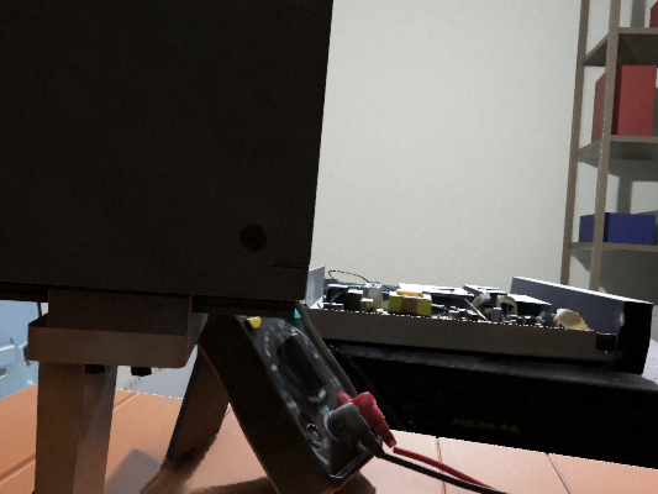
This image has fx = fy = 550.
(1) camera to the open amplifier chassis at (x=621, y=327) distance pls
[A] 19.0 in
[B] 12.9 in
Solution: [A]
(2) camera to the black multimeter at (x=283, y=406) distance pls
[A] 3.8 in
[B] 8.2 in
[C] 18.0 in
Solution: [B]
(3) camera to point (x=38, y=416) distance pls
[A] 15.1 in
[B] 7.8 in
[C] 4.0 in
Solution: [C]
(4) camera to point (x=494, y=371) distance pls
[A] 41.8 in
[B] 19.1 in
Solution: [B]
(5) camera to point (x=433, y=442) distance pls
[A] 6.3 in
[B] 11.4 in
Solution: [B]
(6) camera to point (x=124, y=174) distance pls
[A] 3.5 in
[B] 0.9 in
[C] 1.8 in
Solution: [A]
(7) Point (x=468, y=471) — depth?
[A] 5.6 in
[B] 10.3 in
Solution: [B]
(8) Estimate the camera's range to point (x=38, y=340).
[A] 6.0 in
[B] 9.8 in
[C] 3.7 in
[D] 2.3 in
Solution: [C]
